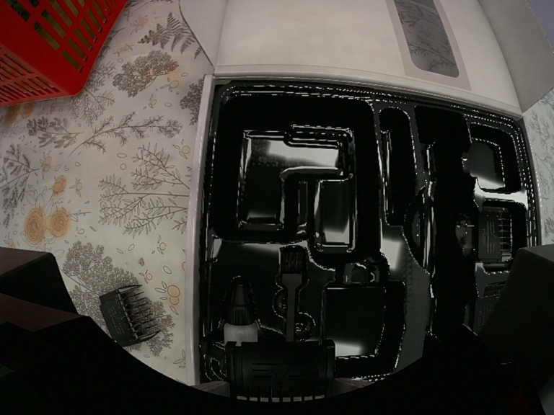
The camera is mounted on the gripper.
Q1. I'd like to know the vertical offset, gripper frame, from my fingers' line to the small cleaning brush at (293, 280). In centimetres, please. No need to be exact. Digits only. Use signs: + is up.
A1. 2

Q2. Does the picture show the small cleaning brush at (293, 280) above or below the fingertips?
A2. above

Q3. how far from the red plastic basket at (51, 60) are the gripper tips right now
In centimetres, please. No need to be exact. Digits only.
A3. 30

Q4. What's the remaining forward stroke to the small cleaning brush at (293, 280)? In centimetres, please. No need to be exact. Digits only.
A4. 6

